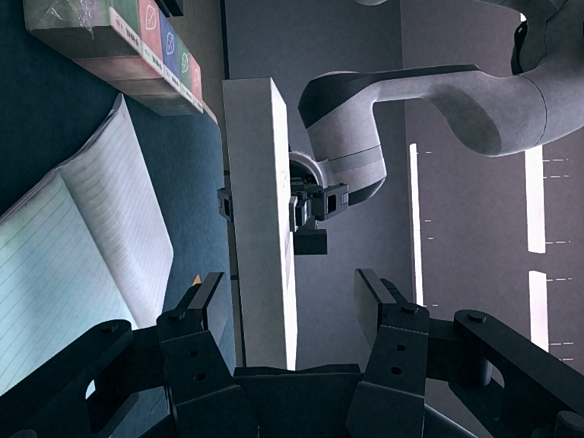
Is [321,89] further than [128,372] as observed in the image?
Yes

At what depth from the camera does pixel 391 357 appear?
77 millimetres

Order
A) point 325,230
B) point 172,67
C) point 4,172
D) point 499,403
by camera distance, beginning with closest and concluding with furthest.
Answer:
point 499,403 < point 4,172 < point 172,67 < point 325,230

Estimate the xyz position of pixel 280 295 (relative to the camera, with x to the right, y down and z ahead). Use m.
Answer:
(-0.006, 0.040, 0.180)

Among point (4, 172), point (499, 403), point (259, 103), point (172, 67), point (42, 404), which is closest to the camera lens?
point (42, 404)

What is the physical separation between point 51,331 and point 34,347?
0.015 metres

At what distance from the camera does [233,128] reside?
162 mm

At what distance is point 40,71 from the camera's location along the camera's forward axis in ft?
0.821

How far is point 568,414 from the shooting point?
6.7 centimetres

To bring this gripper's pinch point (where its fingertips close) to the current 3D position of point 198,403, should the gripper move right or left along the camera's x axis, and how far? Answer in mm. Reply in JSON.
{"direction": "left", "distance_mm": 17}

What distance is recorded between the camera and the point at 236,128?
16.2 centimetres

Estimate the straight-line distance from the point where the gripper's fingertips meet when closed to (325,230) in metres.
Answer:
0.275

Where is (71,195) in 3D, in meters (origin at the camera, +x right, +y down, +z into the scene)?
(-0.174, -0.018, 0.270)

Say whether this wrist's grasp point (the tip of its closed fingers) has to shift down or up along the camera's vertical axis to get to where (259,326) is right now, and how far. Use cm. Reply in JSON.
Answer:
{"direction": "down", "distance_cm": 2.5}

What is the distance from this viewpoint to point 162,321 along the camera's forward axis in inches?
4.14

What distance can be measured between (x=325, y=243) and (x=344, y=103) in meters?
0.184

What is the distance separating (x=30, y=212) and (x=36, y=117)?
7.4cm

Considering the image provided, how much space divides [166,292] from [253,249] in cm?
34.7

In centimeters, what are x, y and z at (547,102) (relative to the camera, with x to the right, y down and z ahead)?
(33.9, -15.5, 45.4)

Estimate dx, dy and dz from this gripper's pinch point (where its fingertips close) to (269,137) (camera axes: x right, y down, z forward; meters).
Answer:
(-0.010, -0.071, 0.011)

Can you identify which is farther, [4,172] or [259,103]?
[4,172]

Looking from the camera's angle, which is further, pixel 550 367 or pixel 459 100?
pixel 459 100

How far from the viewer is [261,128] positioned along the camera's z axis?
16.2cm

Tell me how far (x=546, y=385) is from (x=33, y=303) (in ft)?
0.858

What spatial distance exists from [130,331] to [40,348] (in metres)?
0.173

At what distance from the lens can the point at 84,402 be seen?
0.273 feet

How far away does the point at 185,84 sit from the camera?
0.412m
